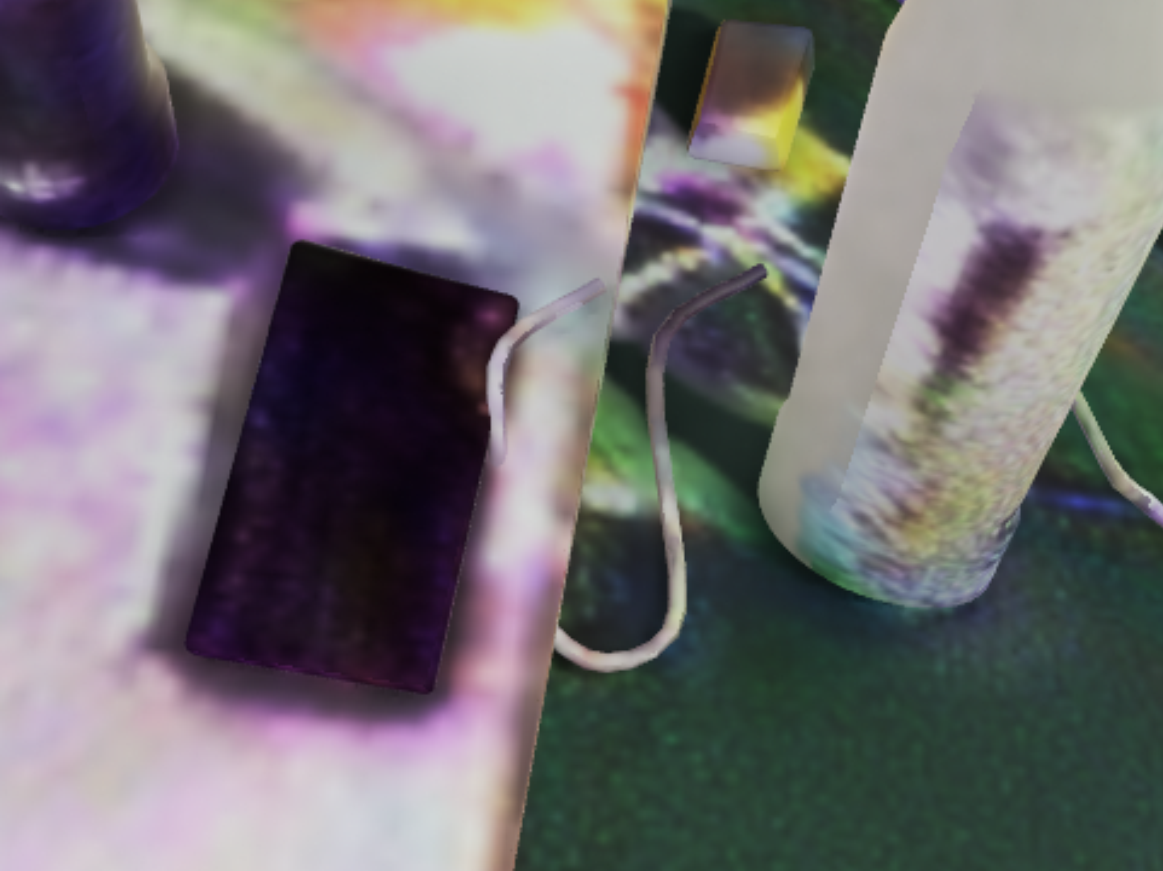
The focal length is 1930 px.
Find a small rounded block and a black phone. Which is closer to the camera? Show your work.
Small rounded block: pixel (770, 81), depth ≈ 70.9 cm
Black phone: pixel (327, 434), depth ≈ 58.2 cm
Compare the depths: 58.2 < 70.9
Closer: black phone
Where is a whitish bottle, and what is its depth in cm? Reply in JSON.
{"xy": [1004, 136], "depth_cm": 43.8}
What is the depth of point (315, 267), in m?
0.61
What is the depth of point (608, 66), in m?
0.68
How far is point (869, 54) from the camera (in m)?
0.75
